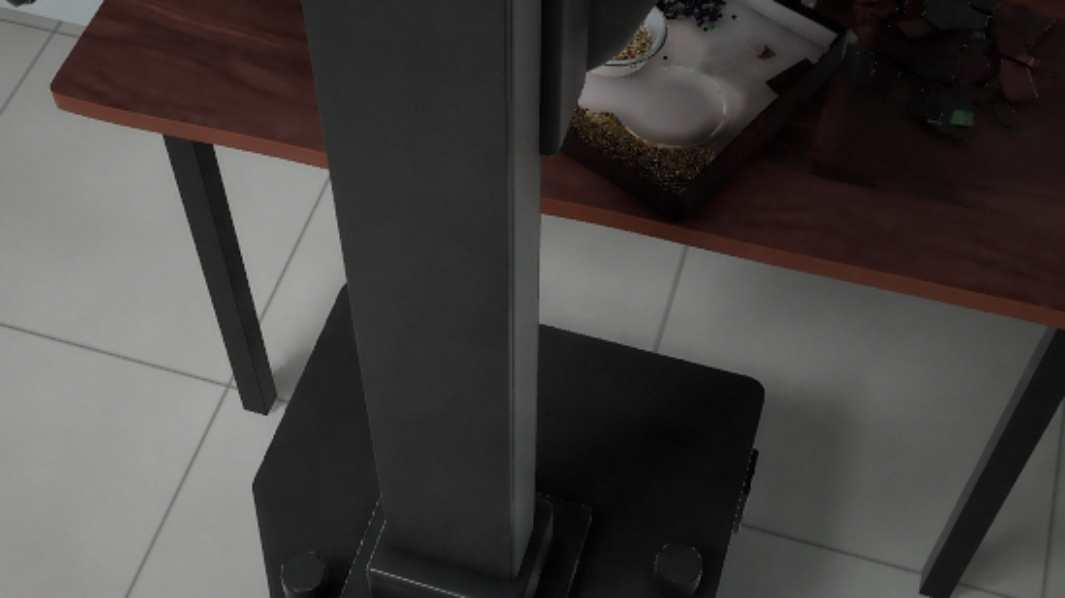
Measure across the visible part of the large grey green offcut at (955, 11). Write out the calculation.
Actual span ≈ 6.3 cm
Endpoints: (923, 11), (979, 11)
Span in pixels = 979 - 923 = 56 px
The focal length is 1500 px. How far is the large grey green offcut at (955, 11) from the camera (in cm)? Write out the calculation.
Depth = focal length × actual span / span in pixels = 1500 × 6.3 / 56 = 168.8 cm
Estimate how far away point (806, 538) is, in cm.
210.2
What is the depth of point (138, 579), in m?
2.091
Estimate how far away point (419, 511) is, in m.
1.573
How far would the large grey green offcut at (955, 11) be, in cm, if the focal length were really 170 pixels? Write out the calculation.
Depth = focal length × actual span / span in pixels = 170 × 6.3 / 56 = 19.1 cm
